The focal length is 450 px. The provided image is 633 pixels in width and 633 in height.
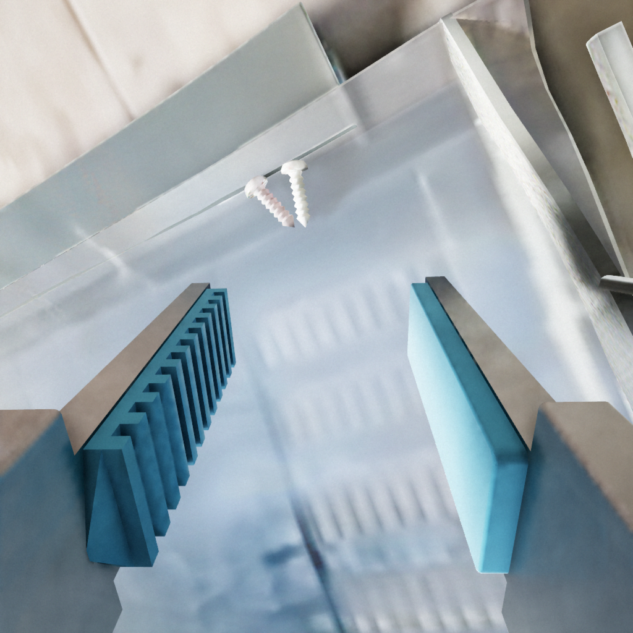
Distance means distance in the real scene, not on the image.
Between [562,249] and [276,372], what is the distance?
82mm

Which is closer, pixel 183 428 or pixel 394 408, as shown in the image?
pixel 183 428

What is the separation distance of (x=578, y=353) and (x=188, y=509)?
122 mm

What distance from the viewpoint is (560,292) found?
10.1cm

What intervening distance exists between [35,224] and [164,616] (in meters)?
0.135

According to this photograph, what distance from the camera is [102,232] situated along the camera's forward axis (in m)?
0.141

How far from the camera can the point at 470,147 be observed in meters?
0.108

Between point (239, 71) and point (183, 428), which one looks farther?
point (239, 71)

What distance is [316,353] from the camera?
0.130 m

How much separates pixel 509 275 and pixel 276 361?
68 millimetres

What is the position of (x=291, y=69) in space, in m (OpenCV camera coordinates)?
(-0.006, -0.060, 0.110)

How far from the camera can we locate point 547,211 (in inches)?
3.51

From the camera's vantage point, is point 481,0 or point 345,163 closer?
point 481,0

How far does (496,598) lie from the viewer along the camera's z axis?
0.112 m

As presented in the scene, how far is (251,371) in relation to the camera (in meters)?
0.138

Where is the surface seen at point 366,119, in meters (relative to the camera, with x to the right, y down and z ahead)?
(0.013, -0.051, 0.116)

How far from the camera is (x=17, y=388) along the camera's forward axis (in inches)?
6.81

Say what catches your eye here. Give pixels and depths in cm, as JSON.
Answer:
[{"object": "screw", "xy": [256, 183], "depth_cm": 12.3}]
